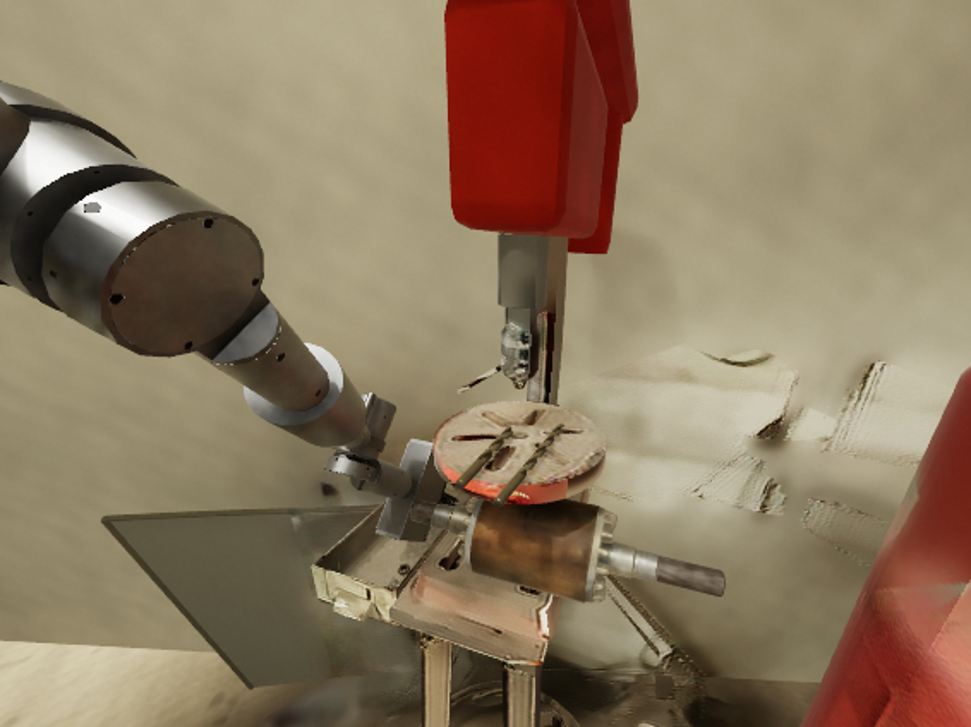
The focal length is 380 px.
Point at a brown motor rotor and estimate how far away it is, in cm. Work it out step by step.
Position in the image: (561, 547)
Edge pixels: (412, 505), (723, 590)
Apparent size = √((723 − 412)² + (590 − 505)²) = 322 px
Physical size ≈ 37.2 cm
Distance = focal length × physical size / apparent size = 380 × 37.2 / 322 = 43.9 cm
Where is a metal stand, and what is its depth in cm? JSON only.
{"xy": [433, 633], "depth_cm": 44.1}
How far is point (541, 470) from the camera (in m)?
0.379
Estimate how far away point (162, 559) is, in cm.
101.5
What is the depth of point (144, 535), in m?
0.978
